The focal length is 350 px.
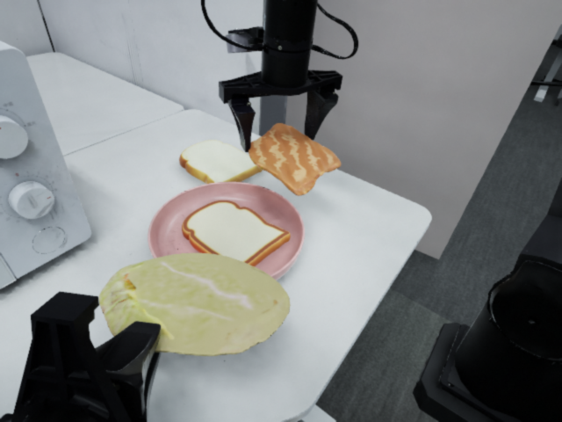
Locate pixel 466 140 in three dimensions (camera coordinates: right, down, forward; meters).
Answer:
(0.652, -0.248, 1.237)

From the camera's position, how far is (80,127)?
0.735 meters

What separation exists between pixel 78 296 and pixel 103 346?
78 millimetres

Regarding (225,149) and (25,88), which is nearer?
(25,88)

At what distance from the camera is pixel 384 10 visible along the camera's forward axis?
3.816 ft

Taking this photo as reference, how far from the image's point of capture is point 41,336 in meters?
0.161

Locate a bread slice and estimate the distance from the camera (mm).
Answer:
[248,227], 502 mm

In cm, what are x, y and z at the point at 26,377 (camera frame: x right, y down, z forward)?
(-12.0, 7.9, 16.6)

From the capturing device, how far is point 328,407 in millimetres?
1047

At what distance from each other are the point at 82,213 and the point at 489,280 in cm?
155.8

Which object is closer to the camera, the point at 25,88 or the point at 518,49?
the point at 25,88

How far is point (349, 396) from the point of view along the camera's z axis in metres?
1.077

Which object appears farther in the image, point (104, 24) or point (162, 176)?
point (104, 24)

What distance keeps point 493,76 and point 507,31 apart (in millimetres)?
129

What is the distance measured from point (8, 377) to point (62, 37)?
1.034m

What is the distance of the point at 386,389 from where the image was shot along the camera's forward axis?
1.101 m

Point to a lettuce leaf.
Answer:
(246, 306)

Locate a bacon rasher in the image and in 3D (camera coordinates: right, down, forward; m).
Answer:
(296, 170), at (0.019, -0.051, 0.444)

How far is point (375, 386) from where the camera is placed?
43.49 inches

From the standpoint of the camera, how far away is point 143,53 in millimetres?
863
